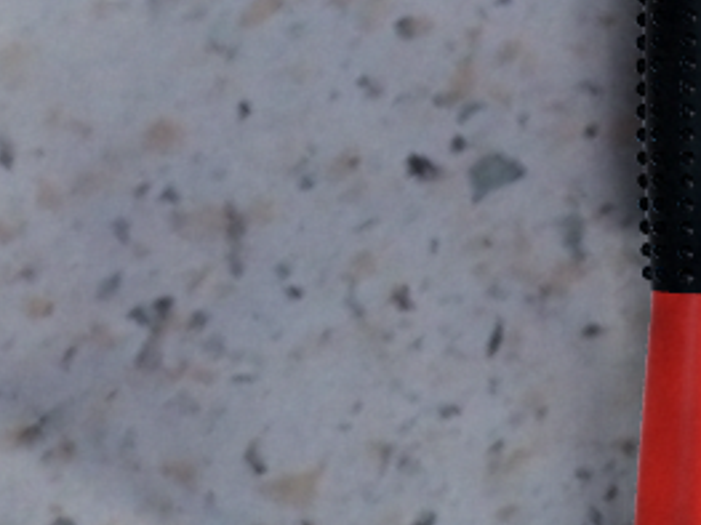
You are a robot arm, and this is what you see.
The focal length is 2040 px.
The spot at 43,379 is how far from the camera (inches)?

8.0 in.

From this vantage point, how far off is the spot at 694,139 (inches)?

7.3 in.

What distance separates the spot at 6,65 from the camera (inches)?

8.0 in.

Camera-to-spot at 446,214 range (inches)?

7.9 in.

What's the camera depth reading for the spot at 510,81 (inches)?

7.9 in.

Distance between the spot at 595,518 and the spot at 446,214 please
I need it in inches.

1.3 in.

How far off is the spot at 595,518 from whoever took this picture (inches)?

7.9 in.

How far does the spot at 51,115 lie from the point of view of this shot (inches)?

8.0 in.

